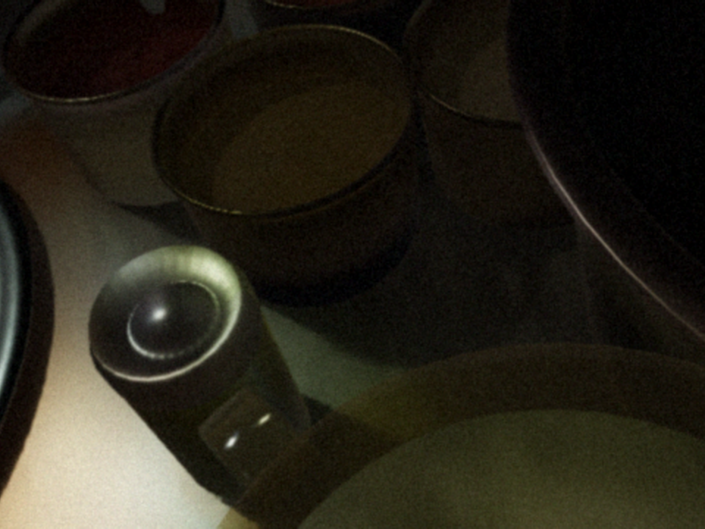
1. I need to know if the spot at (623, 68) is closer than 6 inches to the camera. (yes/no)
no
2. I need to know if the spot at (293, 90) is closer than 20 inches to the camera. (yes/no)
yes
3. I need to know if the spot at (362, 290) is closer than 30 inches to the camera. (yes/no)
yes
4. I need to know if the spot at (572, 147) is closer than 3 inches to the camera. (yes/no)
no
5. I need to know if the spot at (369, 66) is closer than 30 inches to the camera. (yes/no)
yes
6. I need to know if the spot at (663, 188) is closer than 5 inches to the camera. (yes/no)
no
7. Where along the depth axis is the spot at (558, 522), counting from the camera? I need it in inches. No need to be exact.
8 inches
